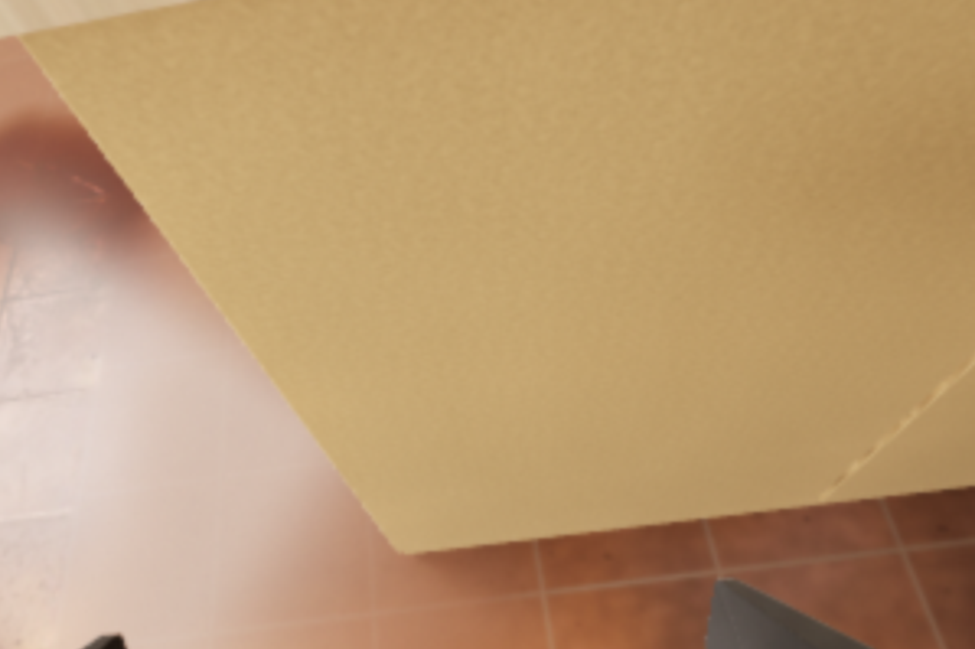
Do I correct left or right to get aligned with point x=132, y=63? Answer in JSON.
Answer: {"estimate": "left"}
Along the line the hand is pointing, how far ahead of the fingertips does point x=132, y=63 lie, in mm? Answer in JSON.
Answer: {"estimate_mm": 195}
